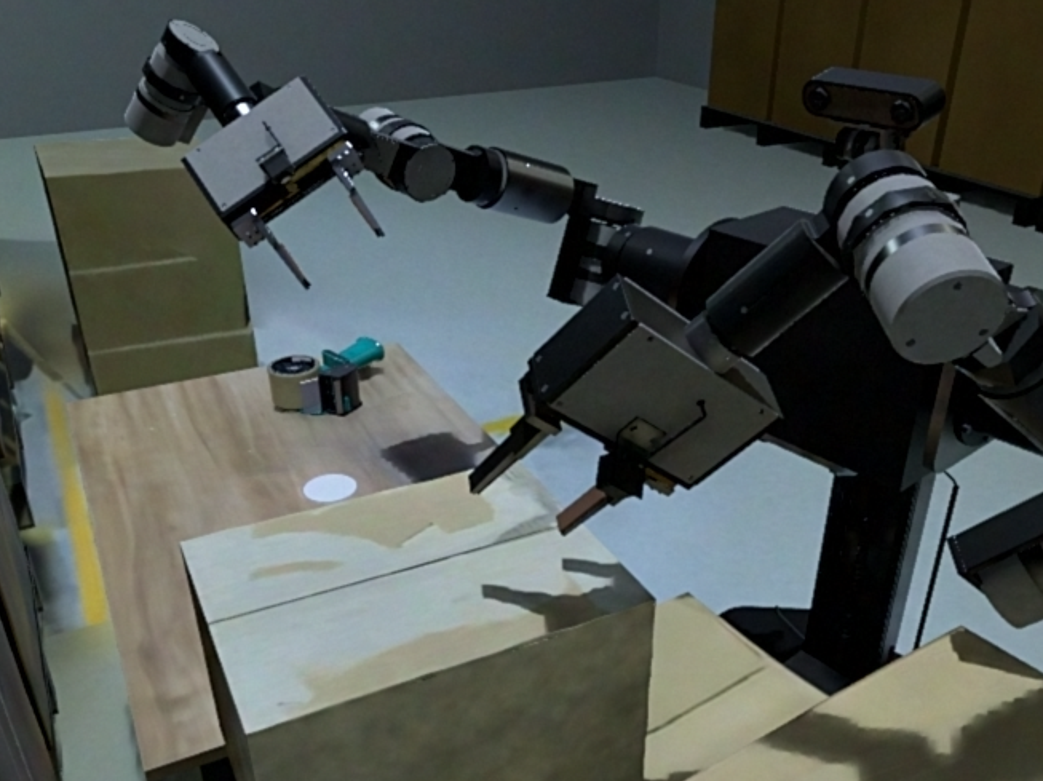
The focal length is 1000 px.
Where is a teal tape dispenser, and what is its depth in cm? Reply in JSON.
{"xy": [325, 395], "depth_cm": 167.0}
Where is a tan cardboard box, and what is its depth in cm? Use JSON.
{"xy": [401, 674], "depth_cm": 63.3}
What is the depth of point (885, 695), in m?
0.725
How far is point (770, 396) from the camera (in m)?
0.647
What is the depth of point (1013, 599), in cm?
72.6
